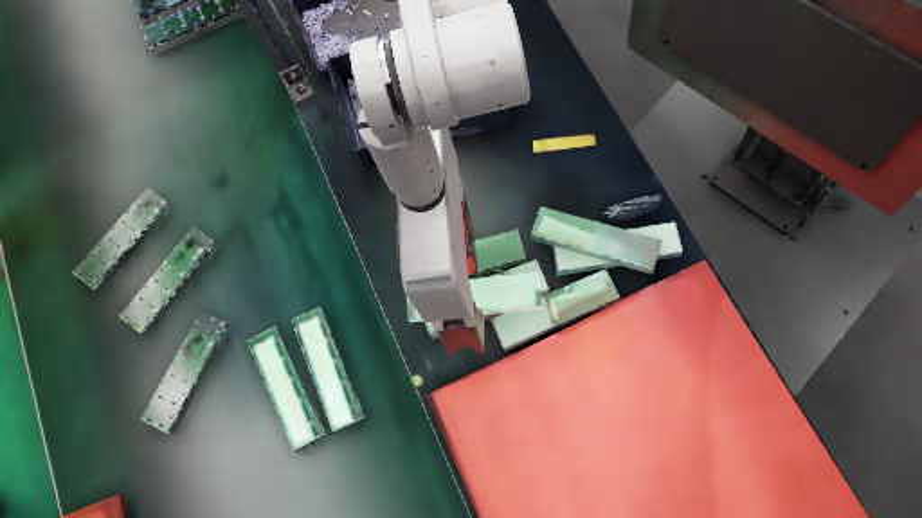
- the circuit board at (175, 389) width across (millimeters): 46
- 3D distance between the circuit board at (175, 389) and the grey metal upright post at (283, 54) (millimeters): 495
- the circuit board at (175, 389) depth (millimeters): 980
- the circuit board at (175, 389) major axis length (millimeters): 158
- depth to the grey metal upright post (millimeters): 1093
